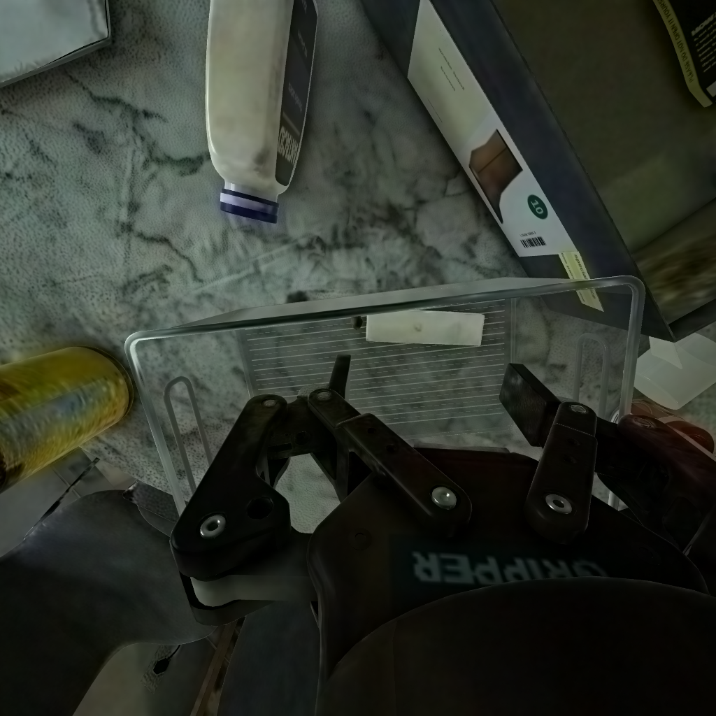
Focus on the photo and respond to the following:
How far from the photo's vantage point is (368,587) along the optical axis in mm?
59

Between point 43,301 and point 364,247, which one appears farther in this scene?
point 43,301

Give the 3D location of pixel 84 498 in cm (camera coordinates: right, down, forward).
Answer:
(-59.1, 30.4, 68.0)

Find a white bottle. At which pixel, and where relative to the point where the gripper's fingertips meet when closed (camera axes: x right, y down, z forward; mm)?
(241,145), offset (-103, -130, 16)

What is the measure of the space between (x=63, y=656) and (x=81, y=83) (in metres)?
1.203

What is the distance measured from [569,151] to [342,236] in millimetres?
161

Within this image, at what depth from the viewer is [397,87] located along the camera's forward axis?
22.9 cm

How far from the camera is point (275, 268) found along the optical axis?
0.877 feet

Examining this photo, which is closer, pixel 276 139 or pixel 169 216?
pixel 276 139

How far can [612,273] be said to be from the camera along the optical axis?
0.542ft

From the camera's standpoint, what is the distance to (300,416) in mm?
111

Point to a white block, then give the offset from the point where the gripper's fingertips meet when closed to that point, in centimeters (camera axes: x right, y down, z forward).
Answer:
(410, 331), offset (0.9, -2.6, 9.1)

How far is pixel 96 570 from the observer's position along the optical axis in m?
0.775

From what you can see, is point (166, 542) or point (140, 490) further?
point (166, 542)

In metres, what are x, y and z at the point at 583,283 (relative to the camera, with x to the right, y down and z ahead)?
(0.103, -0.034, 0.143)

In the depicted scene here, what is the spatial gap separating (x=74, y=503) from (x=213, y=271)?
75.2 centimetres

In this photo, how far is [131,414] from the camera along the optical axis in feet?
1.019

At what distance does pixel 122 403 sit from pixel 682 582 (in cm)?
35.7

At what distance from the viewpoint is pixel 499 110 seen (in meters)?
0.158
